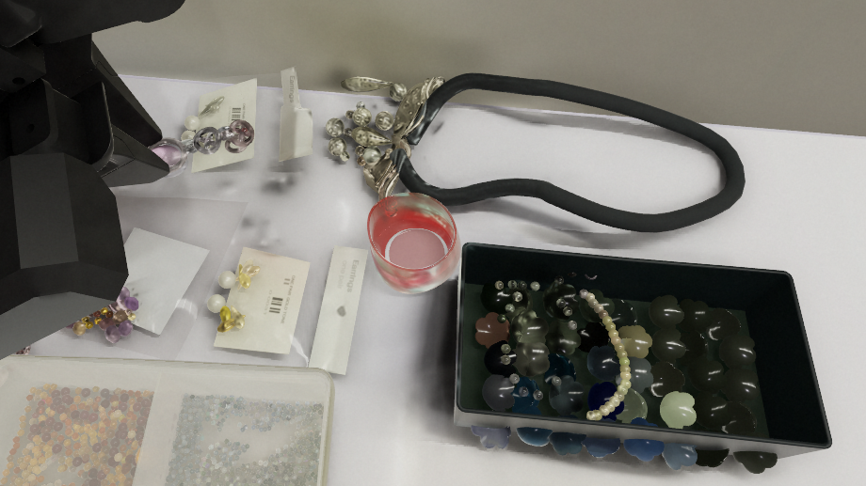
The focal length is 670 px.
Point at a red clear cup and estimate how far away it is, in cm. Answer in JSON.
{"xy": [403, 273], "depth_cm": 29.7}
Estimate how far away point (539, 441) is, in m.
0.267
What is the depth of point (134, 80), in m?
0.384
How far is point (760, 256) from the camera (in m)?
0.329
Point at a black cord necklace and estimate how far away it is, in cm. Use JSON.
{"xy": [376, 174], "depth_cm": 34.3}
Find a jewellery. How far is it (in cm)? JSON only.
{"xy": [175, 147], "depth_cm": 29.8}
